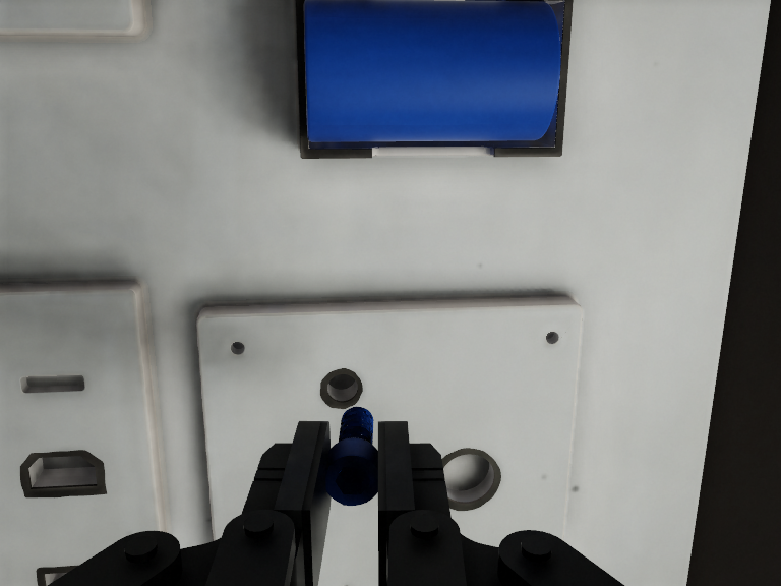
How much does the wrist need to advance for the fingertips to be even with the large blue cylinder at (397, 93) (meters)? Approximately 0.028 m.
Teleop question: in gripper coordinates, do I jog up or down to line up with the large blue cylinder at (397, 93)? Up.
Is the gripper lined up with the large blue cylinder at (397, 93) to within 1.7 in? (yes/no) No.
